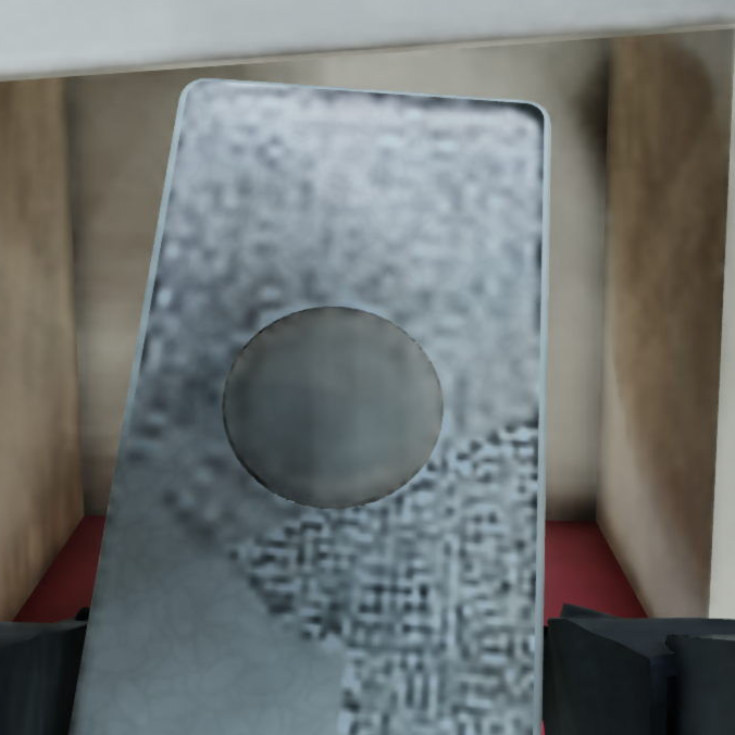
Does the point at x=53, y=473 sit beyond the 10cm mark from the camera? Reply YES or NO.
YES.
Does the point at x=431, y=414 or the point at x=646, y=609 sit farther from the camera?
The point at x=646, y=609.
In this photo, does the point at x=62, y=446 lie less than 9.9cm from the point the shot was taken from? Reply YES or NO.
NO.
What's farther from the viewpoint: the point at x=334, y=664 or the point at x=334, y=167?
The point at x=334, y=167.
